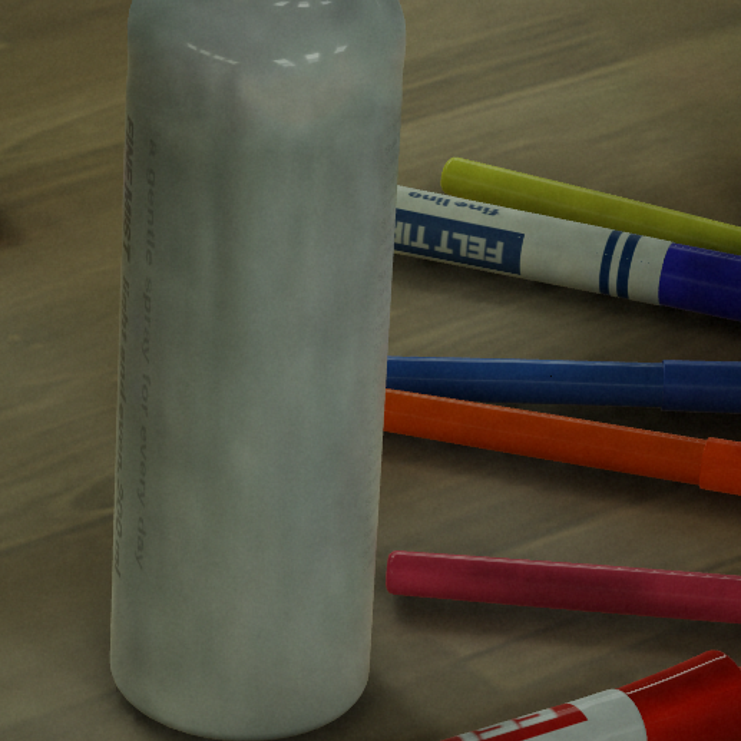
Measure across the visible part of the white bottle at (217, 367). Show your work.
Actual size ≈ 4.9 cm
Endpoints: (117, 365), (386, 372)
Size in the image = √((386 − 117)² + (372 − 365)²) = 269 px
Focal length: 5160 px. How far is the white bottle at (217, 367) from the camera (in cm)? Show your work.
Distance from the camera = focal length × actual size ÷ size in the image = 5160 × 4.9 ÷ 269 = 94.0 cm
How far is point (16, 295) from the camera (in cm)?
110.5
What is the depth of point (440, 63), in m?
1.215
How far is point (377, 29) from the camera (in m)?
0.899
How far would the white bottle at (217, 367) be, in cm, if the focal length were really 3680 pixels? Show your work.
Distance from the camera = focal length × actual size ÷ size in the image = 3680 × 4.9 ÷ 269 = 67.0 cm
